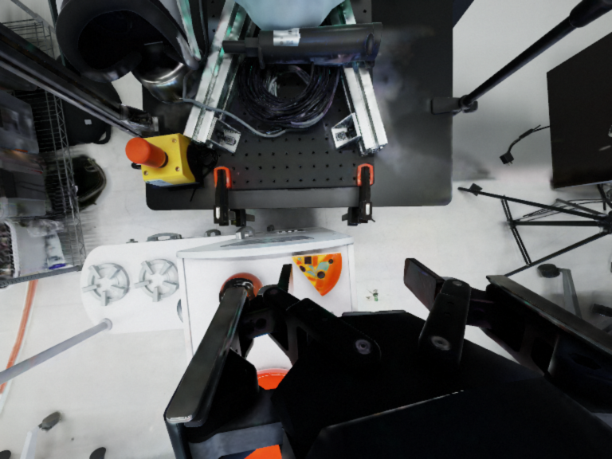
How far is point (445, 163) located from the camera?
393 millimetres

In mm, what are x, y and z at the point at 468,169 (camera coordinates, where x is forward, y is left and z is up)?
(1095, -886, 327)

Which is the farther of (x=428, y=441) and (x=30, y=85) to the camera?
(x=30, y=85)

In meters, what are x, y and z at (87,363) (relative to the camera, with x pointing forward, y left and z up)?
(1.139, 1.237, -0.760)

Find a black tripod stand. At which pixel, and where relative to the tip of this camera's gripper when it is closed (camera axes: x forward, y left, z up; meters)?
[599, 217], offset (0.553, -1.019, 0.072)

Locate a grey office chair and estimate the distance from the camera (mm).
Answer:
[570,295], 988 mm

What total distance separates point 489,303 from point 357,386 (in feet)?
0.29

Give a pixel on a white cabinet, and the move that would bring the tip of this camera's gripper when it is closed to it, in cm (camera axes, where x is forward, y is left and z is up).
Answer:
(330,240), offset (9.0, 0.1, 1.7)

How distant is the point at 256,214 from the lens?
3.632 ft

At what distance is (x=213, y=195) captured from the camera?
15.61 inches

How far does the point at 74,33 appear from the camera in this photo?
0.26 m

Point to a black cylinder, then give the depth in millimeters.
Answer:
[345, 51], 308 millimeters

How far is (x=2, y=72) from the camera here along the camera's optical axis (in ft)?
2.73

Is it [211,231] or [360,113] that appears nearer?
[360,113]

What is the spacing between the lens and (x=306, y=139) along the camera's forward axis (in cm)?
37.9

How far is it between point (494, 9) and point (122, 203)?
2250 millimetres

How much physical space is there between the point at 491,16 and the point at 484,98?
0.42 metres

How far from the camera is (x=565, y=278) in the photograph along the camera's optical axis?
3.320 ft

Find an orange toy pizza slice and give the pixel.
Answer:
(322, 270)

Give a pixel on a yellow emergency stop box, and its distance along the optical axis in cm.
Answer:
[178, 161], 33.3 cm

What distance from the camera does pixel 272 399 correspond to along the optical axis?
0.207 ft

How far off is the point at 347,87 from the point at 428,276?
34.5 cm
